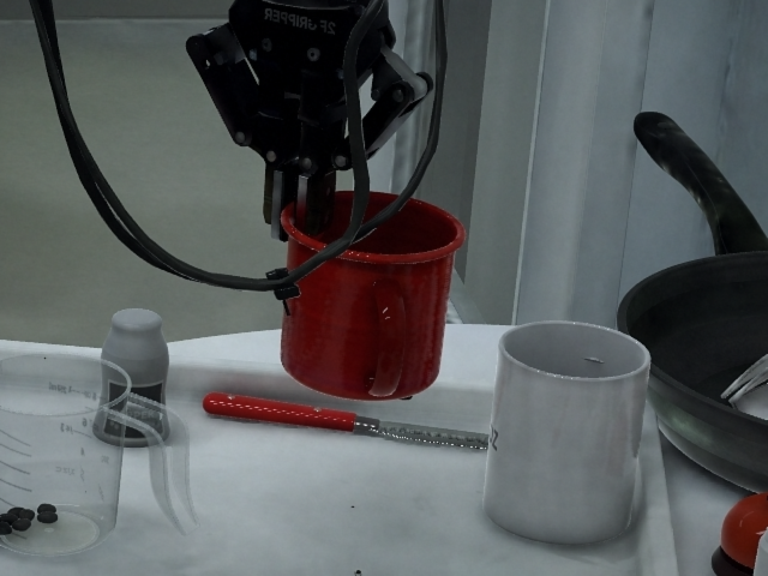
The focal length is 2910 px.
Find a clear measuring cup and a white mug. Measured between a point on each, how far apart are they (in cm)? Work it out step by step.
Clear measuring cup: at (39, 497), depth: about 144.6 cm
White mug: at (579, 424), depth: about 150.6 cm
Difference across the image: about 27.5 cm
Depth difference = 150.6 - 144.6 = 6.0 cm
Total distance = sqrt(difference across the image^2 + depth difference^2) = sqrt(27.5^2 + 6.0^2) = 28.1 cm
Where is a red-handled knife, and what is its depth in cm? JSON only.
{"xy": [281, 411], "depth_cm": 164.5}
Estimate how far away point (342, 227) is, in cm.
145.5
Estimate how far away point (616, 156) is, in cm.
232.5
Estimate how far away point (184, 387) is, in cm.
166.5
